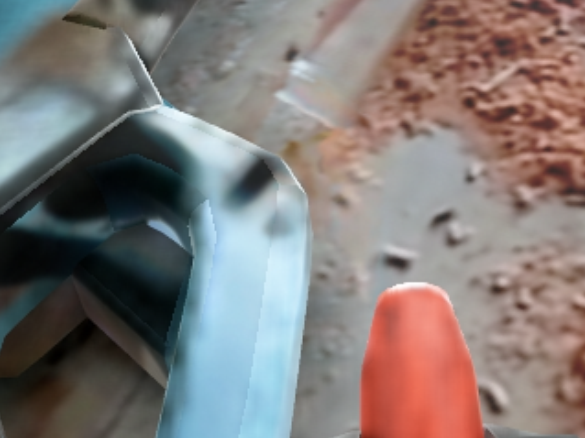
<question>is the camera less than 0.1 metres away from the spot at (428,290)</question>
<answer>no</answer>
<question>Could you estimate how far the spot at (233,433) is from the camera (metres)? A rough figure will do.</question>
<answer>approximately 0.29 metres</answer>
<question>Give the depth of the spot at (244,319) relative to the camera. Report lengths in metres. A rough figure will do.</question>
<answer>approximately 0.31 metres</answer>
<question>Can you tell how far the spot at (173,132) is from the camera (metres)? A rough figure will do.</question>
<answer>approximately 0.36 metres</answer>
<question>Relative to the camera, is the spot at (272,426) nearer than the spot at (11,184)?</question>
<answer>yes</answer>
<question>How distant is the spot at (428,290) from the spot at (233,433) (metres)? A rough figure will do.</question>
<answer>approximately 0.08 metres</answer>
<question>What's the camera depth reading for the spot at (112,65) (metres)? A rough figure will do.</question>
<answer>approximately 0.38 metres</answer>
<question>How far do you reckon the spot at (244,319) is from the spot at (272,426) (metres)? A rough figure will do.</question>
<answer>approximately 0.03 metres</answer>
